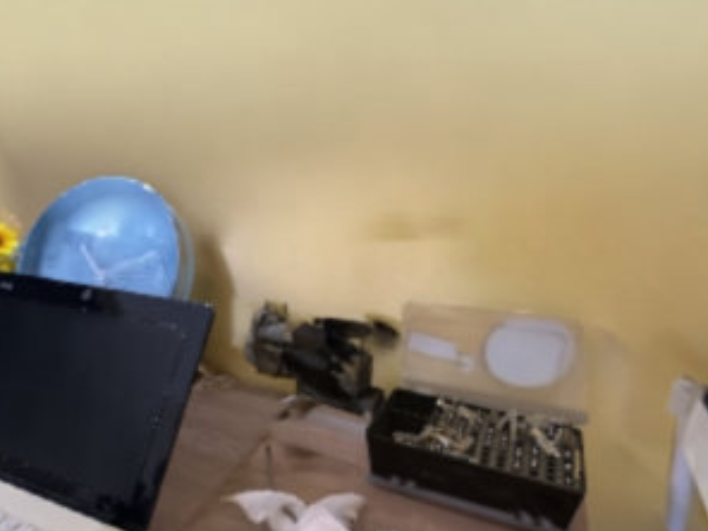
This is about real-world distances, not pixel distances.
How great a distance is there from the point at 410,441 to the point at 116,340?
10.32 inches

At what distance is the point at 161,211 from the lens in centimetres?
55.3

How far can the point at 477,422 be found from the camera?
40.7 centimetres

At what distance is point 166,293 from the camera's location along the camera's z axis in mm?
522

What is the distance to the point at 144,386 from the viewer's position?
337 mm

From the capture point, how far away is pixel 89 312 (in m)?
0.38

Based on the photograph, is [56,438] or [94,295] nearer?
[56,438]

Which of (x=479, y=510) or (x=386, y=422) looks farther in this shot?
(x=386, y=422)

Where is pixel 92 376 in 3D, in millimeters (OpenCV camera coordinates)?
(-212, 89, 352)

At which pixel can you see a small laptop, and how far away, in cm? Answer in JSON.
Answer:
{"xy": [111, 424], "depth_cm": 33.1}

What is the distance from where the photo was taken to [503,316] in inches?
17.09

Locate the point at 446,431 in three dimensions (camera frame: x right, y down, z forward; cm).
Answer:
(7.0, 13.7, 38.4)

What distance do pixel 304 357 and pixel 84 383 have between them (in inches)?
7.50

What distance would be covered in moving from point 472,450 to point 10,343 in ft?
1.32

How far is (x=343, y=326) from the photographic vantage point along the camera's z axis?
16.93 inches

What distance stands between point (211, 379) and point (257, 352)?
0.11 metres

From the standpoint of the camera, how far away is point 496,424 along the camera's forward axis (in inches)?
15.96

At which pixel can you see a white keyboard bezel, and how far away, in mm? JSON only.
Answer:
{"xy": [56, 520], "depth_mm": 292}

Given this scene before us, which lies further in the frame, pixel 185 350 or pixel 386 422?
pixel 386 422
